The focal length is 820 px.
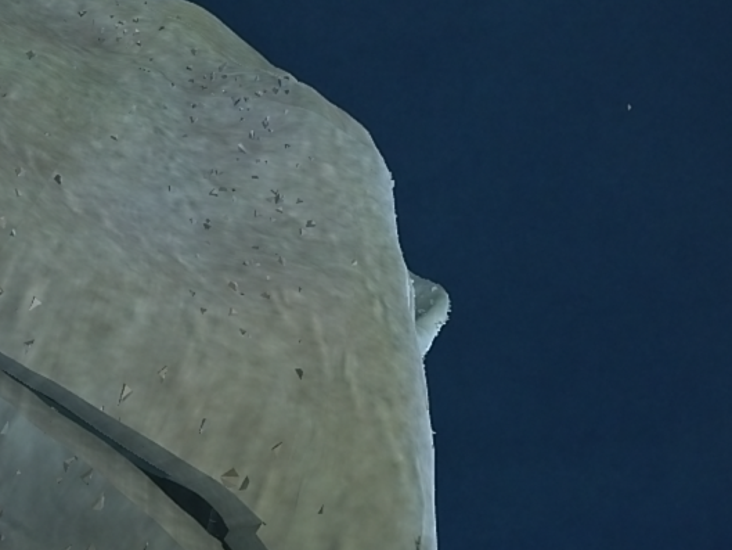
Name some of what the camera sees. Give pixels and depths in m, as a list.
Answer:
- small towel (158, 302): 0.088 m

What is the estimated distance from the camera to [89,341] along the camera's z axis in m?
0.082

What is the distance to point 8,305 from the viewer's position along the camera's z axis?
7.9 centimetres

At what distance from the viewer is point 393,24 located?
0.790ft

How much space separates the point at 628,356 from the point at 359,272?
199mm

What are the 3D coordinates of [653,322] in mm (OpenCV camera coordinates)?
(87, 13, 283)

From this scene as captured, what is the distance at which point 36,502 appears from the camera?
0.081 meters

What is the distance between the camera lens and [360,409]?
3.61 inches

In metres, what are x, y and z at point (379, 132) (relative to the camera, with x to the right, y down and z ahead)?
(0.003, -0.043, 0.249)

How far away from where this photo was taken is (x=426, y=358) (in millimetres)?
272

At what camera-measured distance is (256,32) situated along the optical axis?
233 mm

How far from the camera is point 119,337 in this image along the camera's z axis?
0.083m
